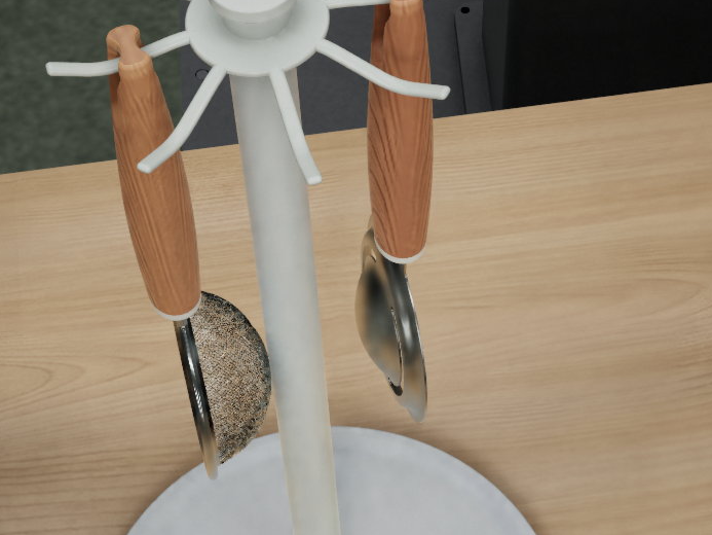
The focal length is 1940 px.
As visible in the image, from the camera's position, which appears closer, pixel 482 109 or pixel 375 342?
pixel 375 342

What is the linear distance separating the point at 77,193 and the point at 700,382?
0.33 meters

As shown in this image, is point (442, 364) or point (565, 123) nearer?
point (442, 364)

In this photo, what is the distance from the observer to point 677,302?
0.95 meters

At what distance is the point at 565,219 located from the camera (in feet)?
3.23

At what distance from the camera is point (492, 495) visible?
88.5 centimetres

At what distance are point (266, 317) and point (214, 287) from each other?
1.109 ft

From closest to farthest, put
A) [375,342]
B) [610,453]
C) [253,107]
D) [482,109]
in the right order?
[253,107] → [375,342] → [610,453] → [482,109]

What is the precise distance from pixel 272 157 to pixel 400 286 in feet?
0.30

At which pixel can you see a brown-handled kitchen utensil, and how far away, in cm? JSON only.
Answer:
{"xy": [397, 209], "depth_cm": 59.1}

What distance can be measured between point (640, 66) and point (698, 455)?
1.203 ft

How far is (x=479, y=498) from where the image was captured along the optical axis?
2.907ft

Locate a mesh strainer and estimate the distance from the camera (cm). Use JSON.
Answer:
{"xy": [134, 91], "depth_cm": 51.5}

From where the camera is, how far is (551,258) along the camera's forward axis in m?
0.97

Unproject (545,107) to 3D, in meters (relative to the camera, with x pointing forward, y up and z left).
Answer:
(1.026, 0.085, -0.100)

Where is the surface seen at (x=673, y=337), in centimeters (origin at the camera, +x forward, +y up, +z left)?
(94.4, -3.4, -15.5)

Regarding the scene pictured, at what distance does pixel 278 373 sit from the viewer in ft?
2.15

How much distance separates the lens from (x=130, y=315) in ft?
3.15

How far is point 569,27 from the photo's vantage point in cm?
117.1
